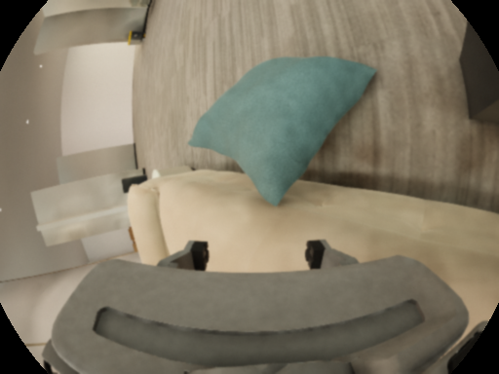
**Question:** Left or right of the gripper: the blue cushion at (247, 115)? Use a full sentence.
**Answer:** Horizontally, the blue cushion is offset from the gripper to the left.

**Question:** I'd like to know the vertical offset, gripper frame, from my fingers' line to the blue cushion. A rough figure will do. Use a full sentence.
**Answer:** In gripper coordinates, the vertical delta from the gripper's pointing axis to the blue cushion is 0.14 m up.

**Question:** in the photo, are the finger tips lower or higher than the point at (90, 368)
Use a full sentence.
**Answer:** The finger tips are higher in the photo.

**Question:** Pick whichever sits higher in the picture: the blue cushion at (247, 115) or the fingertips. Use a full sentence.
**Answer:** In the picture, the blue cushion at (247, 115) appears higher than the fingertips.

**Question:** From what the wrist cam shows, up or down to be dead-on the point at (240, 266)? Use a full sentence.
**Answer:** To point straight at the point at (240, 266), the robot's hand shifts in its camera picture down.

